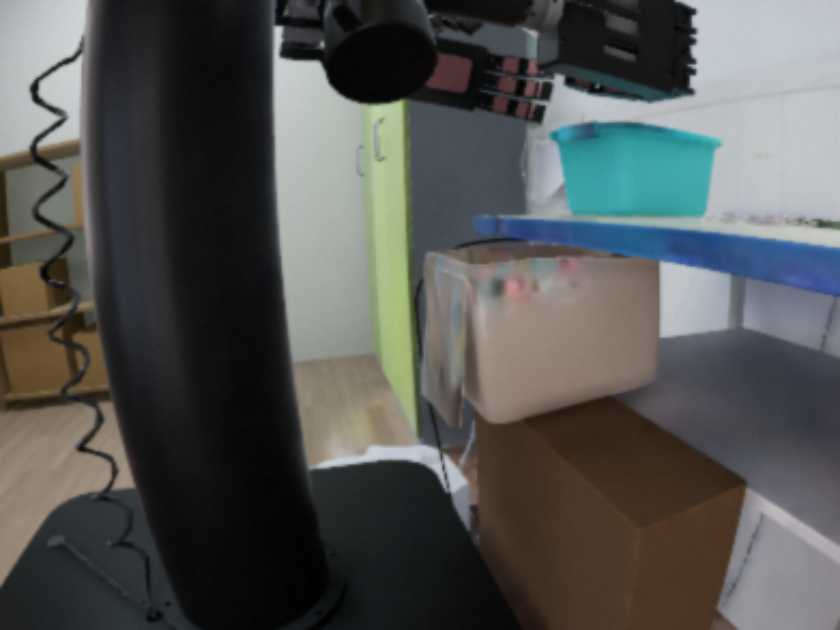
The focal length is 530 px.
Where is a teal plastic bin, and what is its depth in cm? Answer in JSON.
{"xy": [649, 162], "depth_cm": 56.5}
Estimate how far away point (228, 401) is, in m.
0.360
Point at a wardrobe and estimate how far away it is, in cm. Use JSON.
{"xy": [400, 121], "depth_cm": 146.3}
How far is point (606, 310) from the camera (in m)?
0.453
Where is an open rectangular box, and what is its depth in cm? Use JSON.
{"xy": [493, 304], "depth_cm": 41.6}
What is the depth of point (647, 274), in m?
0.458
